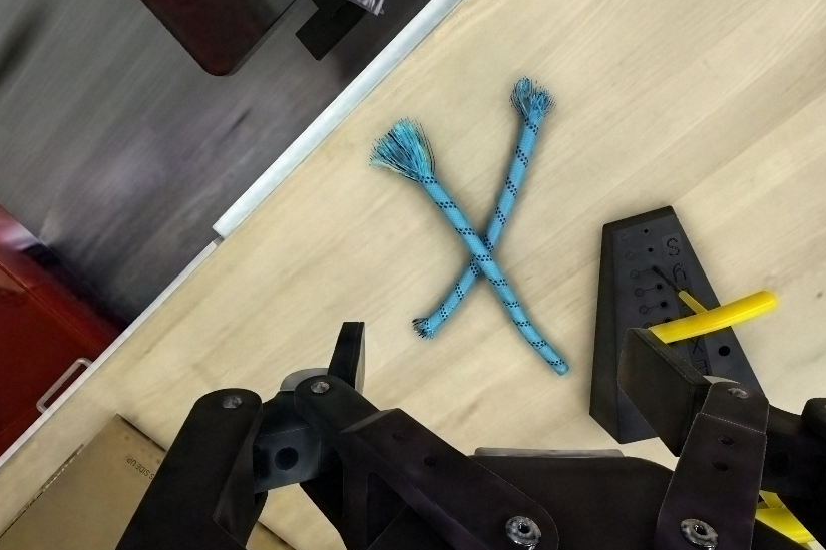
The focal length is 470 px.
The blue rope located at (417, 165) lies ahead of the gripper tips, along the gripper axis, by 23.6 centimetres.
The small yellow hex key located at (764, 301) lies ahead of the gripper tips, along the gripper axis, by 12.2 centimetres.
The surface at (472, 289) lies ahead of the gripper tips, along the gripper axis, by 25.6 centimetres.
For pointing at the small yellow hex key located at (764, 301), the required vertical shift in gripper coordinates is down.
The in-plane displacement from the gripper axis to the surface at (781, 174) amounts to 27.6 centimetres to the right and 3.0 centimetres up.
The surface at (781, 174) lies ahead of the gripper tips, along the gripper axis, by 22.9 centimetres.
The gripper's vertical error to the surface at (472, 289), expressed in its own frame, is 7.8 centimetres down.
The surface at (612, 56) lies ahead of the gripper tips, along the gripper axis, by 23.7 centimetres.
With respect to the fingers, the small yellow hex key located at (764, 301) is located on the right.
